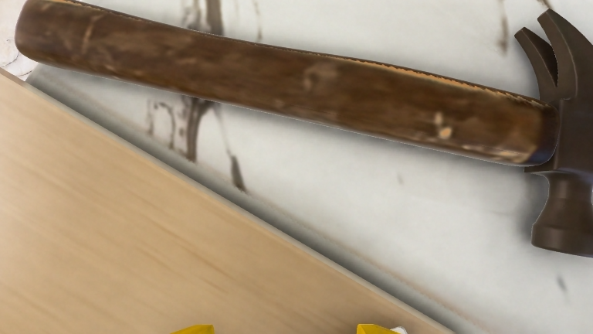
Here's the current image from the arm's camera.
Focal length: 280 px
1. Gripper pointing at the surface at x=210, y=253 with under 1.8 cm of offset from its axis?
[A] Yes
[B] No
[B]
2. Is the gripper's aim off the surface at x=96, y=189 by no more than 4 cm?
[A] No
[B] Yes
[A]
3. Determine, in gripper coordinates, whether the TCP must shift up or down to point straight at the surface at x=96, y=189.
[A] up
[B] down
[A]
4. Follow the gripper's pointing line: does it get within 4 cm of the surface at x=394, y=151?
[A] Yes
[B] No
[B]
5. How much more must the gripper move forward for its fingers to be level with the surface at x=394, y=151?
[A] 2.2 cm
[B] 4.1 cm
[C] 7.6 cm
[C]
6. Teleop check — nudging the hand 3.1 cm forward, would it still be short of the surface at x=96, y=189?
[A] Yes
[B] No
[A]
